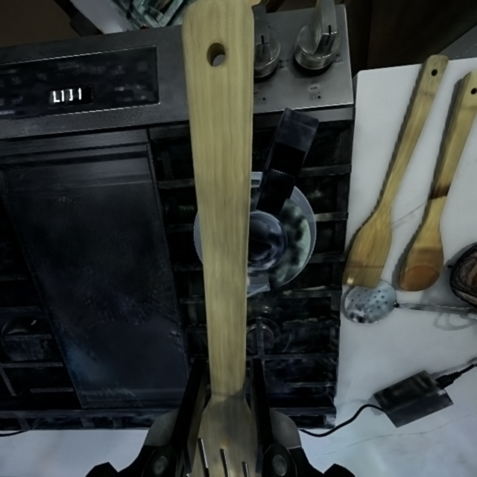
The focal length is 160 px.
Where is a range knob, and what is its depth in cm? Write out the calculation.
Pixel: (319, 30)
Edge pixels: (303, 26), (341, 43)
Apparent span = √((341 − 303)² + (43 − 26)²) = 42 px
True span ≈ 4.8 cm
Depth = focal length × true span ÷ apparent span = 160 × 4.8 ÷ 42 = 18.3 cm
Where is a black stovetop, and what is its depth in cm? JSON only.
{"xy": [333, 291], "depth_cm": 24.8}
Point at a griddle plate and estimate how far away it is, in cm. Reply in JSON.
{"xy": [110, 210], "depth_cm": 23.8}
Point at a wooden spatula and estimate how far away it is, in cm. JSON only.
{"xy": [225, 286], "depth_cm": 8.2}
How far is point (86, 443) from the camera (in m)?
0.40
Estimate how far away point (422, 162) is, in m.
0.23
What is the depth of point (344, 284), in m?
0.28
